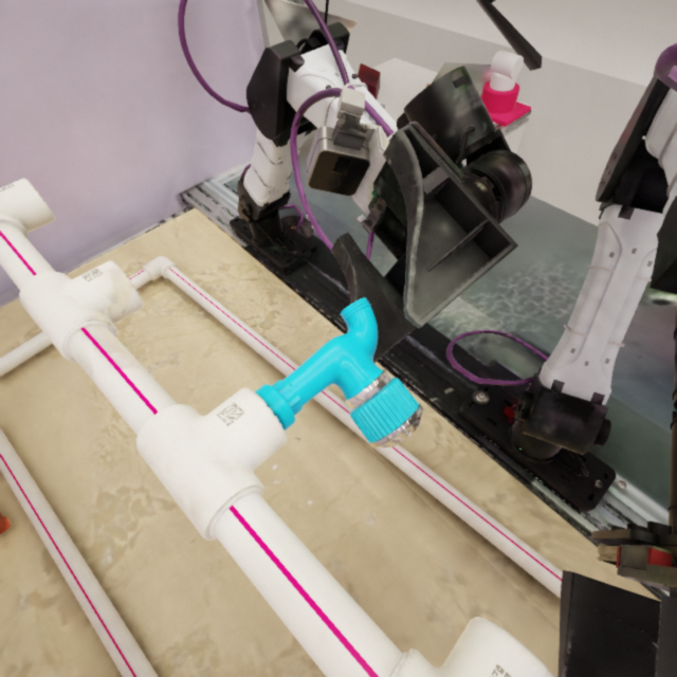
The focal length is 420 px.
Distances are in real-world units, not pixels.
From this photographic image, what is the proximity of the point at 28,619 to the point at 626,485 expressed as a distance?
2.498ft

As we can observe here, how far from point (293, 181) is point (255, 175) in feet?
1.140

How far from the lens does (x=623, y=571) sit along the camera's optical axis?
0.147 metres

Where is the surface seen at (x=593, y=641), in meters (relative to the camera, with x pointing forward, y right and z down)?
(0.189, 0.114, 0.136)

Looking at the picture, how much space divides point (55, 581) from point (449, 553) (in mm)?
491

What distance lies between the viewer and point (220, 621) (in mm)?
491

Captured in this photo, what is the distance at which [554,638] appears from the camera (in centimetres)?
46.4

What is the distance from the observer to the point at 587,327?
17.05 inches

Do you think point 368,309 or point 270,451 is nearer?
point 270,451

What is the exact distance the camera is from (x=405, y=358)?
2.263ft

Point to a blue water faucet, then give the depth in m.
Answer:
(378, 422), 0.238 m

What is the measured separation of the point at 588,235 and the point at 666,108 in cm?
54.2

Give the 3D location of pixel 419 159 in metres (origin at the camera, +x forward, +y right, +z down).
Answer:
(0.260, 0.050, -0.111)

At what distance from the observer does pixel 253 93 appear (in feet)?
1.624

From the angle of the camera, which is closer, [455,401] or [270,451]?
[270,451]

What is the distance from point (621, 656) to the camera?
7.26 inches

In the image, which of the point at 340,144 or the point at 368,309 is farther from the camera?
the point at 340,144

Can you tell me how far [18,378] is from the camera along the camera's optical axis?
2.350 feet
